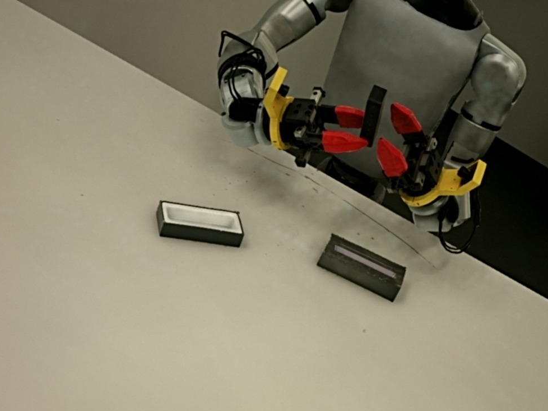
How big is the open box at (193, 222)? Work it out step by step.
True span ≈ 11.1 cm
Edge pixels: (156, 217), (243, 230)
Span in the image = √((243 - 156)² + (230 - 217)²) = 88 px
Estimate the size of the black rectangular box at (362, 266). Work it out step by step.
True span ≈ 11.2 cm
Edge pixels: (324, 248), (401, 285)
Span in the image = √((401 - 324)² + (285 - 248)²) = 85 px
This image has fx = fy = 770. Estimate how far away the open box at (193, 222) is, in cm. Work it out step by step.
Depth = focal length × true span / span in the image = 770 × 11.1 / 88 = 97.1 cm
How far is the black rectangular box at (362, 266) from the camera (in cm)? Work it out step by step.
Depth = focal length × true span / span in the image = 770 × 11.2 / 85 = 101.5 cm
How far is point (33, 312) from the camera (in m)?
0.779
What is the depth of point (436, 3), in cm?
111.1
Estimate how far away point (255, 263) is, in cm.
97.6
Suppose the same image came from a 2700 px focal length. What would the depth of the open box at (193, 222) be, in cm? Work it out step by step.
Depth = focal length × true span / span in the image = 2700 × 11.1 / 88 = 340.6 cm
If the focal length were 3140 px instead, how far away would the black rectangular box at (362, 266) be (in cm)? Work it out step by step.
Depth = focal length × true span / span in the image = 3140 × 11.2 / 85 = 413.7 cm
